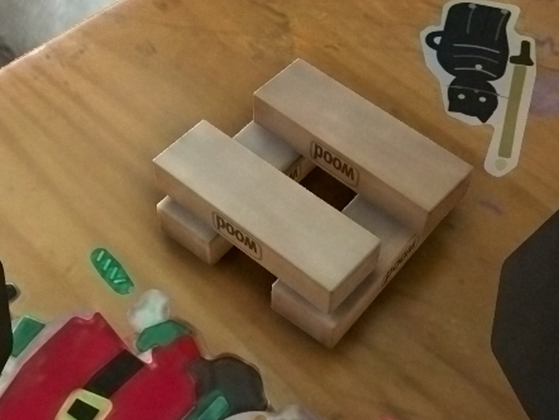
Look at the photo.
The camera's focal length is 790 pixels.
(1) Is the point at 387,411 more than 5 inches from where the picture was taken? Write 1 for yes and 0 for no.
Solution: 1
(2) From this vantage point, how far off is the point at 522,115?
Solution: It's 31.2 centimetres away.
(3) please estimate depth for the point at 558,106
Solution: The camera is 31.5 centimetres from the point at 558,106.
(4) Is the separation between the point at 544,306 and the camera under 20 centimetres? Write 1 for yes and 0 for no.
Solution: 1
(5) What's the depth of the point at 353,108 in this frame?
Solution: Close to 27.2 centimetres.
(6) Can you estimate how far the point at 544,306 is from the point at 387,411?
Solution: It comes to 16.7 centimetres.
